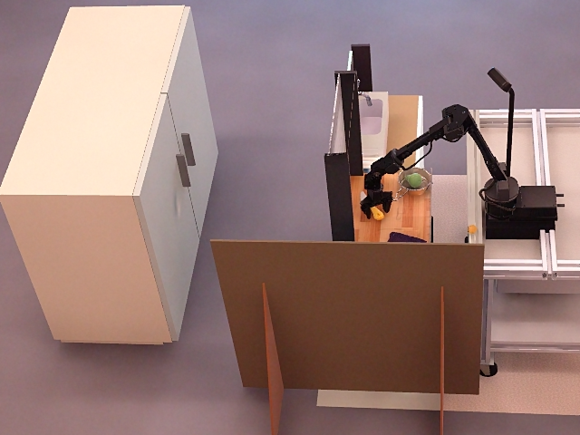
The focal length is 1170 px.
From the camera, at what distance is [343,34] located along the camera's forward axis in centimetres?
476.7

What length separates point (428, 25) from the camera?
4.75 meters

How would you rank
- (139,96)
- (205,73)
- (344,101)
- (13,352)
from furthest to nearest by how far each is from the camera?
(205,73) > (13,352) > (139,96) > (344,101)

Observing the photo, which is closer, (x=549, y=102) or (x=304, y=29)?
(x=549, y=102)

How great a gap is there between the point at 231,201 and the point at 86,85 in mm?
798

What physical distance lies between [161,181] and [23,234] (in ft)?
1.41

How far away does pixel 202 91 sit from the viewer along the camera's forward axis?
13.144 ft

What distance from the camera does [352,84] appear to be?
3.20 metres

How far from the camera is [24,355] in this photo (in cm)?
376.4

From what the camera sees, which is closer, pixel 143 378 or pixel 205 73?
pixel 143 378

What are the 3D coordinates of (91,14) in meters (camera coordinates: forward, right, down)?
(3.833, -0.653, -0.668)

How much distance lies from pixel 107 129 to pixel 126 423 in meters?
0.89

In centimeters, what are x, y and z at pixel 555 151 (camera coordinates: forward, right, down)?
(351.4, 80.1, -19.8)

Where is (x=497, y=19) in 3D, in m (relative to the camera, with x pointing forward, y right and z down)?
(4.740, 0.845, -0.804)

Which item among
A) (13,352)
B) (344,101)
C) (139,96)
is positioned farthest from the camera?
(13,352)

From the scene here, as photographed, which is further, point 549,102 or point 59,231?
point 549,102

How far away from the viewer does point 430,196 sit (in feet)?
11.04

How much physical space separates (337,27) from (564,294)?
5.828 feet

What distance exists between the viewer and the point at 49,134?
3432 mm

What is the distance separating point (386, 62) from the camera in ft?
15.14

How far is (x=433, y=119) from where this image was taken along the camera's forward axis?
436.1 centimetres

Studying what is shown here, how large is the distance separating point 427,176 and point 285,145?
3.396ft

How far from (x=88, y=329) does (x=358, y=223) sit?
972 mm
